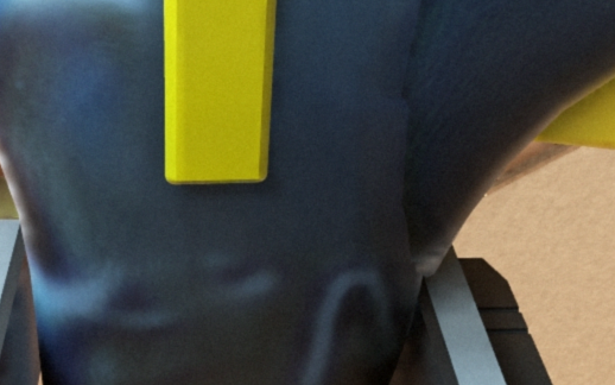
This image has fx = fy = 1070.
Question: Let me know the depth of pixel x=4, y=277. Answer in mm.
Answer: Its depth is about 128mm.

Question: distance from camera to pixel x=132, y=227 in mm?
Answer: 108mm from the camera.

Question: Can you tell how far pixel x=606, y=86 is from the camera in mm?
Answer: About 119mm.

